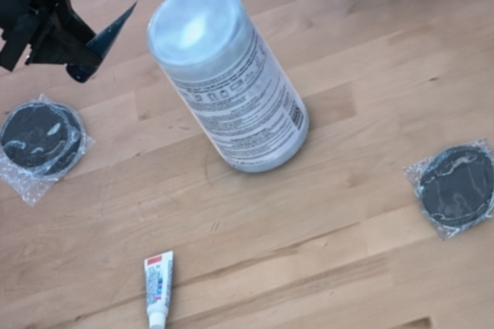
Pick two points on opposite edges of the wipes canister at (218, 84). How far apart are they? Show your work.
Physical span ≈ 10.7 cm
Edge pixels: (186, 105), (271, 52)
Span in the image = √((271 - 186)² + (105 - 52)²) = 100 px
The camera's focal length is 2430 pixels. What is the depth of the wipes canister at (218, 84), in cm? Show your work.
Depth = focal length · physical span / span in the image = 2430 · 10.7 / 100 = 260.0 cm
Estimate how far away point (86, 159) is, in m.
2.769
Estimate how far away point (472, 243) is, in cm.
252.3
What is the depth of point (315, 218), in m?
2.611
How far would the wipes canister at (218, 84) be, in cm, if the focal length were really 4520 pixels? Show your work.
Depth = focal length · physical span / span in the image = 4520 · 10.7 / 100 = 483.6 cm
